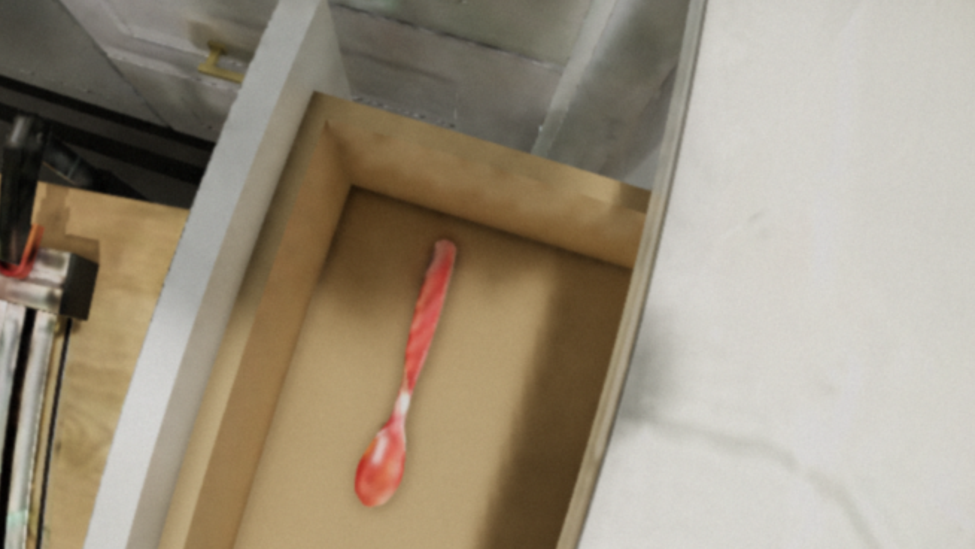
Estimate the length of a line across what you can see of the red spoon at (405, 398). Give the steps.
Actual size ≈ 16.3 cm
Endpoints: (368, 505), (456, 252)
Size in the image = √((456 - 368)² + (505 - 252)²) = 268 px
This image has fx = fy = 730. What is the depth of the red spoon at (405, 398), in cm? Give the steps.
Distance from the camera = focal length × actual size / size in the image = 730 × 16.3 / 268 = 44.4 cm
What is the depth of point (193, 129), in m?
1.030
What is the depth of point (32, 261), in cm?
38.0
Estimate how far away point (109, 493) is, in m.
0.256
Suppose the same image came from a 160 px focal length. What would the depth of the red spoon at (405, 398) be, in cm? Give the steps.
Distance from the camera = focal length × actual size / size in the image = 160 × 16.3 / 268 = 9.7 cm
